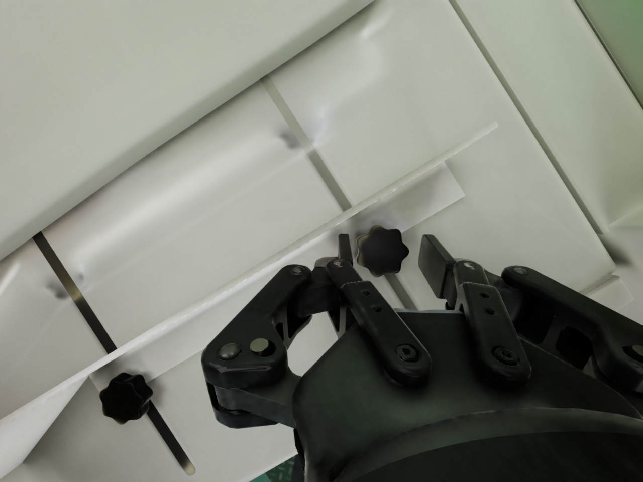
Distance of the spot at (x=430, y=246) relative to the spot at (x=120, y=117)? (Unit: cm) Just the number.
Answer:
20.6
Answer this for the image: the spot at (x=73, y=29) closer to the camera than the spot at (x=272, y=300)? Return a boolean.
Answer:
false
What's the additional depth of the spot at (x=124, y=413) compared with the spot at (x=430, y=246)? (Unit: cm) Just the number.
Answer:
3.3
